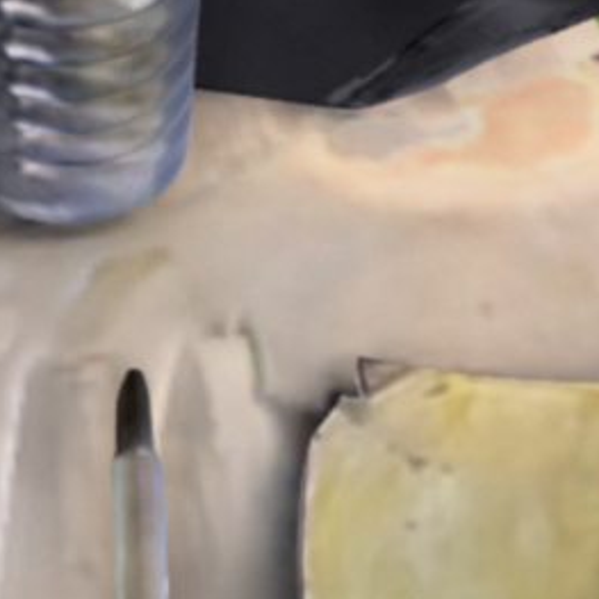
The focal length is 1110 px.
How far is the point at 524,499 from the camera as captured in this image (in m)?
0.212

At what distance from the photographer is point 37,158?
0.235 meters

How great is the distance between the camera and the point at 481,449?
21.8 cm

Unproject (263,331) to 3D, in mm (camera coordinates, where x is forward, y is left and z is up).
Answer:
(242, 8, -7)

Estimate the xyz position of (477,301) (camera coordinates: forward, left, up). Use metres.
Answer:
(0.256, -0.039, -0.001)

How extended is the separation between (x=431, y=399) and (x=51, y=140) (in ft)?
0.312

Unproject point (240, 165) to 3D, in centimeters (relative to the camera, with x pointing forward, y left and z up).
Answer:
(27.7, 1.5, 3.3)

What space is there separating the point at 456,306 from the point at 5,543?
11.3 cm

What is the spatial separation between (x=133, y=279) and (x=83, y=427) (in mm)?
42

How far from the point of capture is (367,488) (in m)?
0.209

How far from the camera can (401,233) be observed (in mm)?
268

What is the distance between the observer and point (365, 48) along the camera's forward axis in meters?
0.300

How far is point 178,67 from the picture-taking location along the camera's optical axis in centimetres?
23.9

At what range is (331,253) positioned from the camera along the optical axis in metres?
0.261

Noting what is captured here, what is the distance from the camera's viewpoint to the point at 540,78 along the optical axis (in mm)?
315
